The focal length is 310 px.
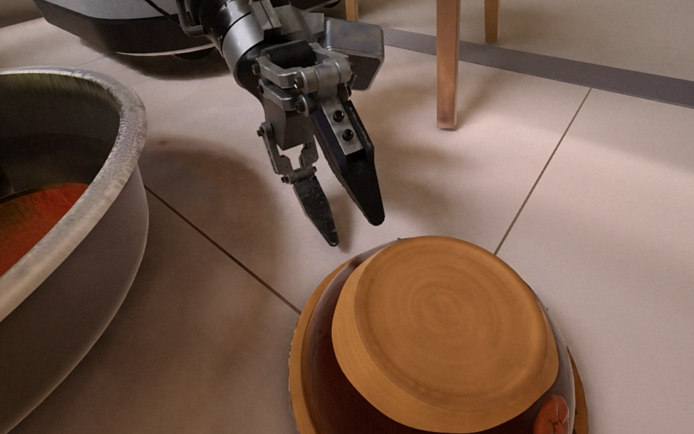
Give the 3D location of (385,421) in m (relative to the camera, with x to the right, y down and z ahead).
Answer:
(0.015, 0.081, 0.123)

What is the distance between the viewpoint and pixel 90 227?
138 millimetres

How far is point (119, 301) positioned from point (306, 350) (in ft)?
0.437

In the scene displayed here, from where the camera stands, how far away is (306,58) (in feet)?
0.547

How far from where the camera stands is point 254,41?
0.600ft

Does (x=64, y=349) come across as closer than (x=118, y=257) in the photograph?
Yes

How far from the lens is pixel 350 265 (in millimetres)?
180

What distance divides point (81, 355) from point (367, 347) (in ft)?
0.579

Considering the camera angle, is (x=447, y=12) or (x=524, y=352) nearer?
(x=524, y=352)

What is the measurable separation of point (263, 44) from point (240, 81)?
0.033m

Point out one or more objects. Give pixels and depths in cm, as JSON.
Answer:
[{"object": "wooden stool", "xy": [449, 4], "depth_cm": 29.6}]

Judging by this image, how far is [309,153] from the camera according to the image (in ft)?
0.820

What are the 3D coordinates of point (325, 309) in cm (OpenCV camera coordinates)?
(-1.1, 4.9, 16.4)

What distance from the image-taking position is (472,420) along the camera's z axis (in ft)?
0.371

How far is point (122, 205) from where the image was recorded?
0.187m

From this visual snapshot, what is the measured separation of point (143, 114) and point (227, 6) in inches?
3.50

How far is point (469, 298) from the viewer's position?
0.473 ft

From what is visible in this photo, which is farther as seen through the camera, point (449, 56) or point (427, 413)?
point (449, 56)
